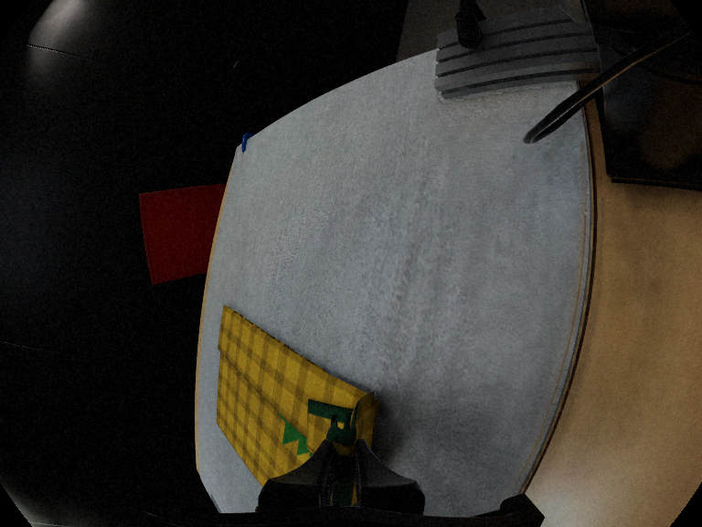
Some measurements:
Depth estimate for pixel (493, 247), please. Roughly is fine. Roughly 18cm from the viewpoint.
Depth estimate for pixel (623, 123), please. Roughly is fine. Roughly 9cm from the viewpoint.
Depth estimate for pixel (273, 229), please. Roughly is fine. Roughly 39cm from the viewpoint.
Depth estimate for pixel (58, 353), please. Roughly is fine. Roughly 52cm from the viewpoint.
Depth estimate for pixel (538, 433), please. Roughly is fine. Roughly 13cm from the viewpoint.
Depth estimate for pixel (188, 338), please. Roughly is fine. Roughly 86cm from the viewpoint.
